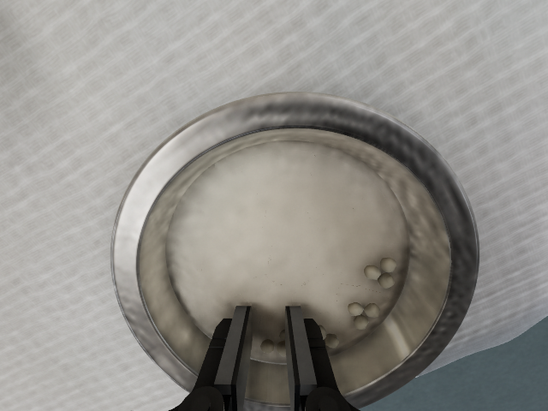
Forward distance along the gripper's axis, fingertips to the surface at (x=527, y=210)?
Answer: 3.2 cm
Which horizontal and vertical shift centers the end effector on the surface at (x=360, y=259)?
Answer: 4.1 cm right; 3.1 cm up
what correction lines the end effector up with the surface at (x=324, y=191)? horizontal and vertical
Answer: 2.3 cm right; 6.2 cm up
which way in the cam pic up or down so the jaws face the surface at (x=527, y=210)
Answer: up
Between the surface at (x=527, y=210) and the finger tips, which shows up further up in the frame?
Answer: the surface at (x=527, y=210)
